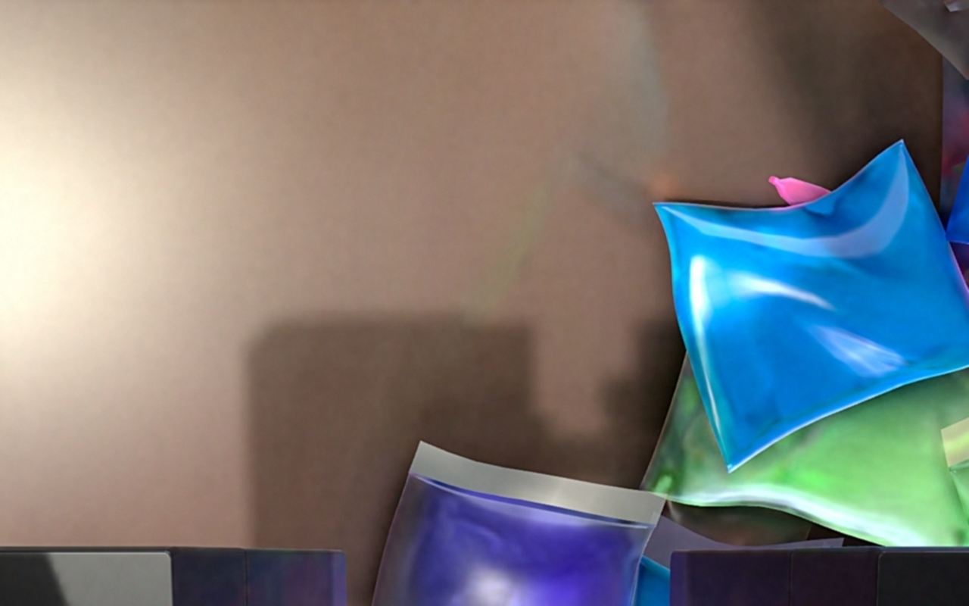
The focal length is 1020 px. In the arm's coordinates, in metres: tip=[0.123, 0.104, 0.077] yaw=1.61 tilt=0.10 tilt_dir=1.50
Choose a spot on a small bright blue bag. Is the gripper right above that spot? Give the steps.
Small bright blue bag: at (855, 273)
Going straight down, the gripper lands at: (481, 489)
Gap right in the image ≈ 0.072 m
Gap up in the image ≈ 0.048 m
Image right, in the arm's axes = (cos(yaw), sin(yaw)) = (cos(1.61), sin(1.61)) = (-0.039, 0.999)
Image up, in the arm's axes = (-sin(yaw), cos(yaw)) = (-0.999, -0.039)
Move = gap right · image right + gap up · image up = 0.072 · (-0.039, 0.999) + 0.048 · (-0.999, -0.039) = (-0.051, 0.070) m
New position = tip + move = (0.123, 0.104) + (-0.051, 0.070) = (0.072, 0.174) m
Length of the move = √((-0.051)² + 0.070²) = 0.087 m
Lined up (within 0.02 m)? 0.087 ≥ 0.02, so no
